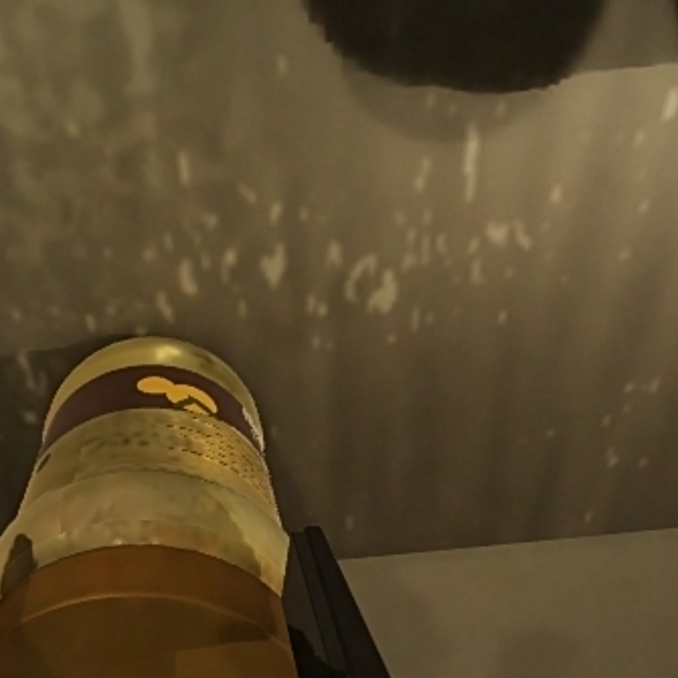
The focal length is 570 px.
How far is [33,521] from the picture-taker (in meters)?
0.13

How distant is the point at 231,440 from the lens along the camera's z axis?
191 mm

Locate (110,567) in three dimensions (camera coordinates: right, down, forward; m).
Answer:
(-0.054, 0.055, 0.115)

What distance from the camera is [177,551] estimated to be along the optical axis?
125 mm

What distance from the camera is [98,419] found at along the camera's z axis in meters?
0.18

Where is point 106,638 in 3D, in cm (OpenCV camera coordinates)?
(-5.4, 7.1, 11.2)

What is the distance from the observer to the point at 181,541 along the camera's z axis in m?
0.13

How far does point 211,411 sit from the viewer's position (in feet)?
0.65

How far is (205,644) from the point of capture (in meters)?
0.12

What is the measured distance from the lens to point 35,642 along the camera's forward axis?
0.11m

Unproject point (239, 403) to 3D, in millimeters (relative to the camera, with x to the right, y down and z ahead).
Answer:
(-46, 31, 231)

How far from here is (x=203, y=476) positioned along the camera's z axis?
0.16 meters
